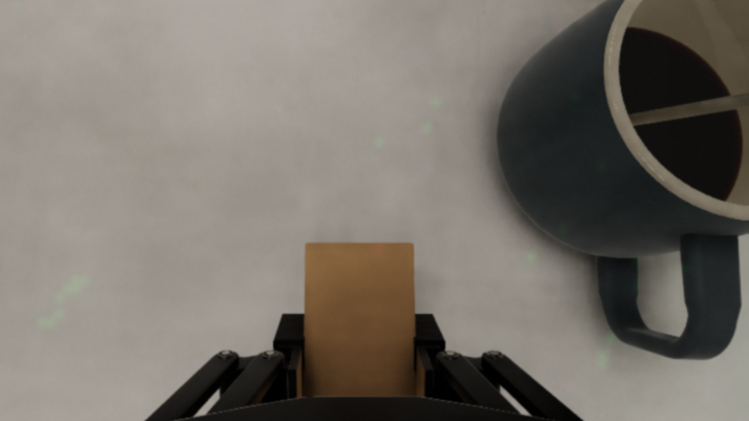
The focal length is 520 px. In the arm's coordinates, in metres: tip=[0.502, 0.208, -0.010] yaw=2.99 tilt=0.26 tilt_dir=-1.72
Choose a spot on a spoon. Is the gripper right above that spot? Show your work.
Spoon: at (719, 105)
Going straight down, the gripper lands at: (354, 322)
Error right in the picture ≈ 0.109 m
Error up in the picture ≈ 0.070 m
Picture right, in the arm's axes = (cos(yaw), sin(yaw)) = (cos(2.99), sin(2.99)) = (-0.989, 0.151)
Picture up, in the arm's axes = (-sin(yaw), cos(yaw)) = (-0.151, -0.989)
Move = error right × picture right + error up × picture up = 0.109 × (-0.989, 0.151) + 0.070 × (-0.151, -0.989) = (-0.118, -0.053) m
Goal = tip + move = (0.502, 0.208) + (-0.118, -0.053) = (0.384, 0.155) m
Length of the move = √((-0.118)² + (-0.053)²) = 0.129 m
Lined up (within 0.02 m)? 0.129 ≥ 0.02, so no
